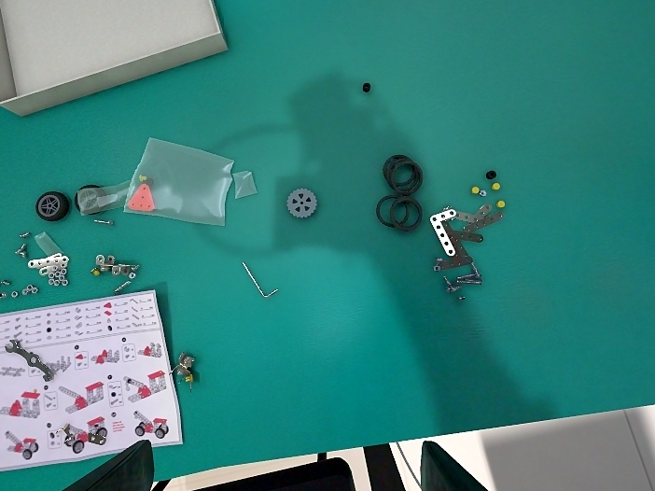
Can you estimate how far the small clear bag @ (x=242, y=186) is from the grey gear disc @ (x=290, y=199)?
Around 6.0 centimeters, point to point.
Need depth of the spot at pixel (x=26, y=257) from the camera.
I'd estimate 29.8 centimeters.
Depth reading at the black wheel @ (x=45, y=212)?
The black wheel @ (x=45, y=212) sits about 29.8 centimeters away.
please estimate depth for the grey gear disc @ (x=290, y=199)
It's 30.2 centimeters away.
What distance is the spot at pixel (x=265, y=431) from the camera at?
The depth is 28.5 centimeters.
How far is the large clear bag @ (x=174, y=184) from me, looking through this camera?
30.3 centimeters, roughly.
